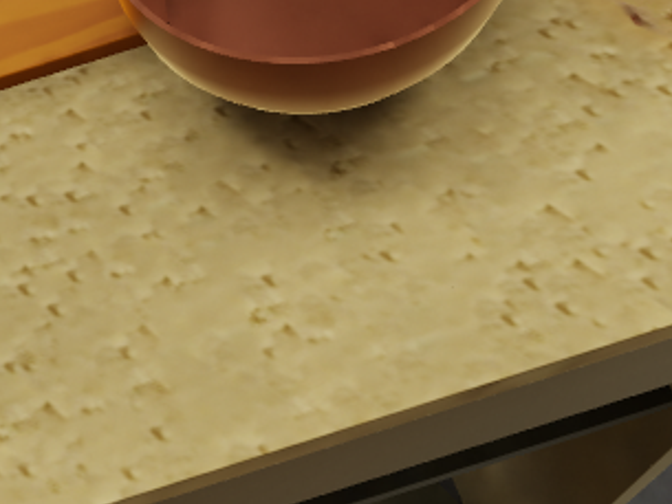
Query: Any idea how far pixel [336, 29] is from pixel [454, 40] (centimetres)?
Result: approx. 7.4 cm
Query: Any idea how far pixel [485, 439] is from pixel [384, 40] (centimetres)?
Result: approx. 19.6 cm
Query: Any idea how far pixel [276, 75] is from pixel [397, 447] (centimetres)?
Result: approx. 17.7 cm
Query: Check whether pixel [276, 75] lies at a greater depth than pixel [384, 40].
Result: no
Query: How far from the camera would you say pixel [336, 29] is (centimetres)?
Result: approx. 49.0 cm
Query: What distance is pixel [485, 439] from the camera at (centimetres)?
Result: approx. 51.3 cm
